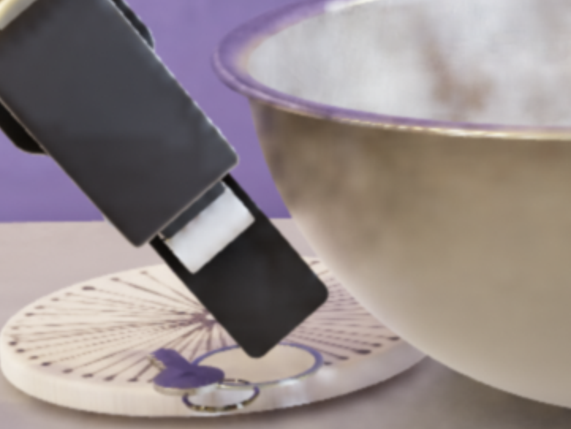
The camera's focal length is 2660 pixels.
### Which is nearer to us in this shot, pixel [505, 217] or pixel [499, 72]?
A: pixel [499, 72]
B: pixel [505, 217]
B: pixel [505, 217]

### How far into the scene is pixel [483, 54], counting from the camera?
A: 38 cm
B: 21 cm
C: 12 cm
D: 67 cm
D: 67 cm

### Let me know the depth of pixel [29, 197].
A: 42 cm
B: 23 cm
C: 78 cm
C: 78 cm

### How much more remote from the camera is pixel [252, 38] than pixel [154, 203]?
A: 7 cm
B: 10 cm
B: 10 cm

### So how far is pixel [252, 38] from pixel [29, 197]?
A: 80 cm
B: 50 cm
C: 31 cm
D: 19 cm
D: 19 cm

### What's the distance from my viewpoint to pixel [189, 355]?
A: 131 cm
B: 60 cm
B: 60 cm

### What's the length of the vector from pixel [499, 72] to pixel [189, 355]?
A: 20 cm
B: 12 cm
B: 12 cm

